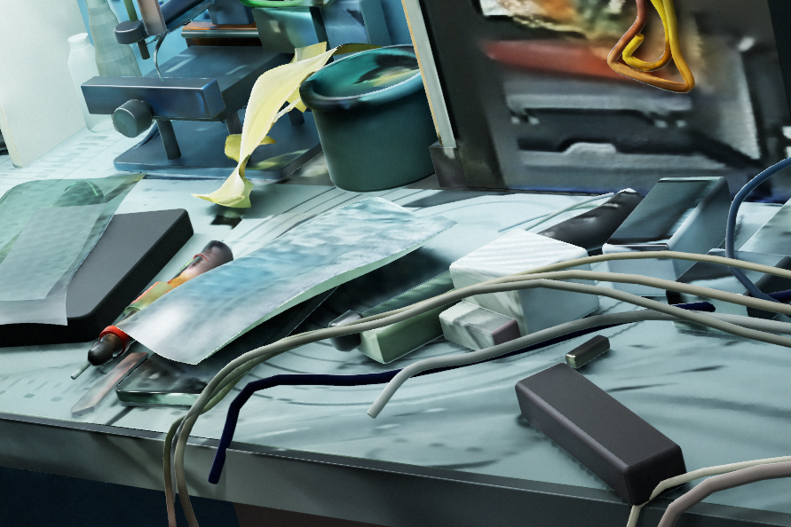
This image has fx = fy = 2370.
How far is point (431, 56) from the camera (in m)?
1.31
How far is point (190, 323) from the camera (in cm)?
120.4
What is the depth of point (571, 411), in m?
1.02
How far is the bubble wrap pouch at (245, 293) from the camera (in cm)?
130.1
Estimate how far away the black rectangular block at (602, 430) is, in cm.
102.0
